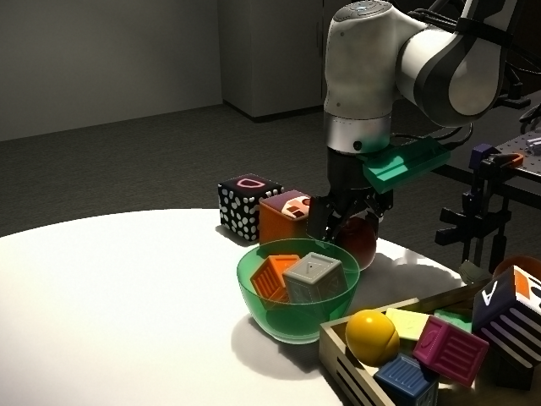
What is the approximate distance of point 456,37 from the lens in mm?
740

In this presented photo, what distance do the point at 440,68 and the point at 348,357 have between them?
33.6cm

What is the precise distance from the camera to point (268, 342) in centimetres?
81.5

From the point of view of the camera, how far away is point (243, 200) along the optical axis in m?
1.013

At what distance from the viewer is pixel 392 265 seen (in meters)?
0.973

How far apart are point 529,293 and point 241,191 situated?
475 millimetres

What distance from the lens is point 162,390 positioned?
0.741 meters

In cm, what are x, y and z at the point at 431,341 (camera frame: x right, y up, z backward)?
(16.7, -14.4, -68.3)

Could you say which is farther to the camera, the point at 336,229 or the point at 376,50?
the point at 336,229

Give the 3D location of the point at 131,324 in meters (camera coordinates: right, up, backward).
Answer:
(-0.180, -0.157, -0.853)

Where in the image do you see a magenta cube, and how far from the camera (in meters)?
[440, 338], 0.667 meters

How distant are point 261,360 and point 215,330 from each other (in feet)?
0.279

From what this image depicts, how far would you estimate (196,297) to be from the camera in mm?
906

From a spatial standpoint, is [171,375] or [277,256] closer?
[171,375]

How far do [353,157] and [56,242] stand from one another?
1.663 feet

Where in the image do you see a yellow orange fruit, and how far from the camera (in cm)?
(367, 329), 68.9 cm

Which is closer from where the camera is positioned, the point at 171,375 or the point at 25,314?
the point at 171,375

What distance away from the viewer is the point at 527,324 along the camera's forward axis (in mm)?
672

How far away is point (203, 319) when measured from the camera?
860mm
